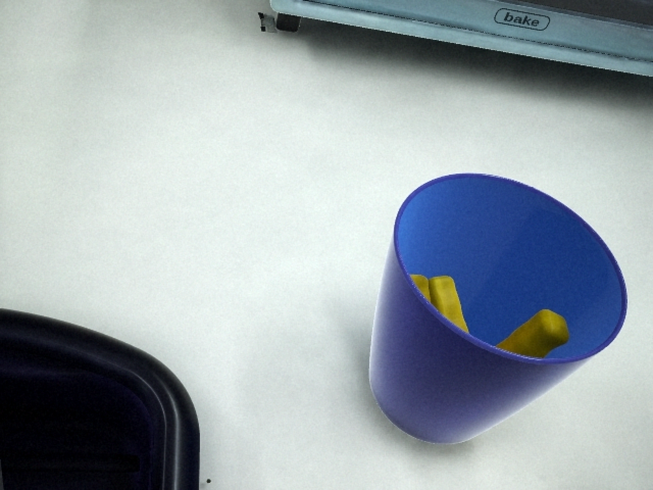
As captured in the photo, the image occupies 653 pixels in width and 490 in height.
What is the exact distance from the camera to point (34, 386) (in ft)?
0.774

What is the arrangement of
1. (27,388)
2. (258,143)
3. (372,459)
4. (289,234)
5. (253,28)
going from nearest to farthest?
(27,388)
(372,459)
(289,234)
(258,143)
(253,28)

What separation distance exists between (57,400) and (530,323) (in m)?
0.162

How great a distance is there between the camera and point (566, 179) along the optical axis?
0.409 metres

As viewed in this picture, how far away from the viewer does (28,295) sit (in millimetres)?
280

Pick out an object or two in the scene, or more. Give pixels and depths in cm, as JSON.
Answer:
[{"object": "blue cup", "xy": [425, 388], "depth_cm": 24.1}]

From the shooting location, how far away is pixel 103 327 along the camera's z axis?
279 millimetres

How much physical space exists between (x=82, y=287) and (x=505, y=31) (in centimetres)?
26.8

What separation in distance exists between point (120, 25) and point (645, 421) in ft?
1.068

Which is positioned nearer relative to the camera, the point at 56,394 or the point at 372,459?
the point at 56,394

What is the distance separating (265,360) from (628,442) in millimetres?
149

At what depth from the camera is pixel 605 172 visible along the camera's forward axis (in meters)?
0.422

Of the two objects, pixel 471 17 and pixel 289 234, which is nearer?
pixel 289 234

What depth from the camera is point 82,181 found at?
325mm

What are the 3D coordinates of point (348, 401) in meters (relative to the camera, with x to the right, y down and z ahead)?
(0.008, 0.059, 0.282)

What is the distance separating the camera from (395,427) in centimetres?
28.0

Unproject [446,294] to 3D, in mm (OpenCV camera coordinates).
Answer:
(44, 18, 273)

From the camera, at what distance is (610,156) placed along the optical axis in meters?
0.434
